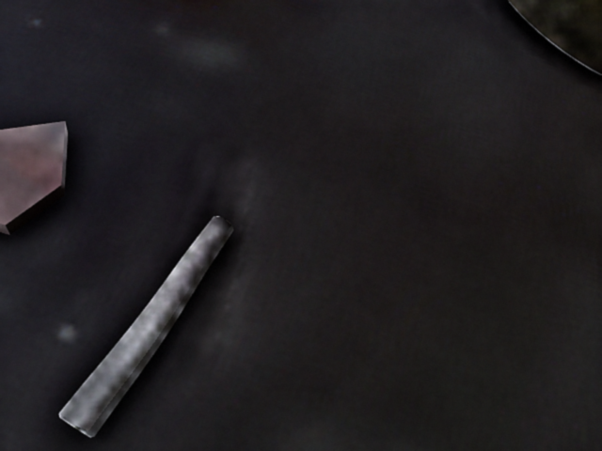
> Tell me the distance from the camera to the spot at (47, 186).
186 mm.
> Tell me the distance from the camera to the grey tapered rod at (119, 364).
153 mm.
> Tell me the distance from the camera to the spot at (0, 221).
179 mm.
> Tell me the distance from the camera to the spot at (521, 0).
263 mm.
